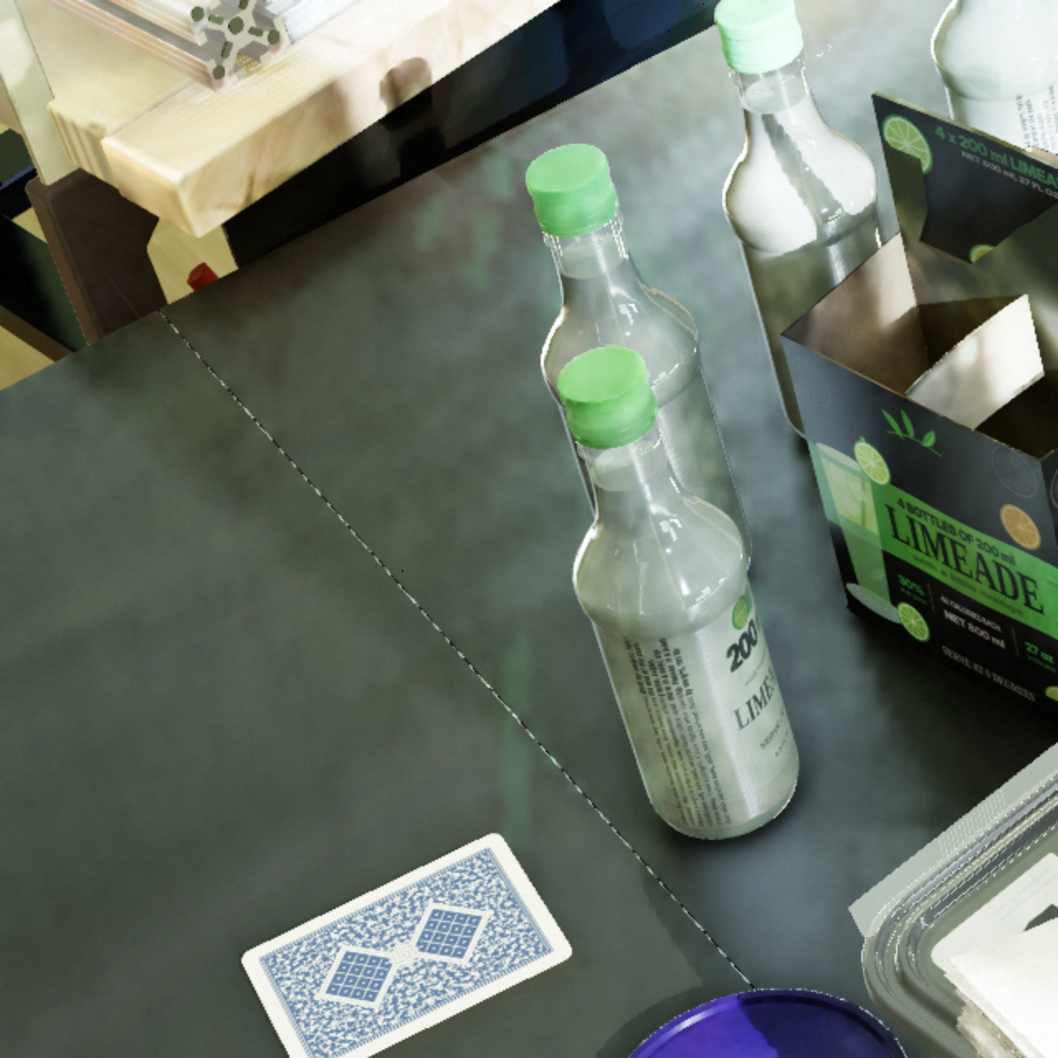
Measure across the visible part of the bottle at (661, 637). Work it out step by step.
Actual size: about 4.7 cm
Endpoints: (601, 656), (756, 608)
Size in the image = sqrt((756 - 601)^2 + (656 - 608)^2) = 162 px
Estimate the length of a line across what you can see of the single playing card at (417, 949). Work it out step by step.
Actual size: about 8.8 cm
Endpoints: (272, 1021), (537, 891)
Size in the image = sqrt((537 - 272)^2 + (1021 - 891)^2) = 295 px
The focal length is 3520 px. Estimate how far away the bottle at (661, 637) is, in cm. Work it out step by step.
Depth = focal length * actual size / size in the image = 3520 * 4.7 / 162 = 102.1 cm
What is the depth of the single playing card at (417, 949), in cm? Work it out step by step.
Depth = focal length * actual size / size in the image = 3520 * 8.8 / 295 = 105.0 cm
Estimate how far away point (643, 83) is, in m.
1.401
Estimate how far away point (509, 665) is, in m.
1.150
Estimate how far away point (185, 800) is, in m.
1.140
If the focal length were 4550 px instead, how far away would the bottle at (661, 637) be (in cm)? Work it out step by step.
Depth = focal length * actual size / size in the image = 4550 * 4.7 / 162 = 132.0 cm
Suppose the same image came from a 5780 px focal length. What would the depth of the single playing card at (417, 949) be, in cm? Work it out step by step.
Depth = focal length * actual size / size in the image = 5780 * 8.8 / 295 = 172.4 cm
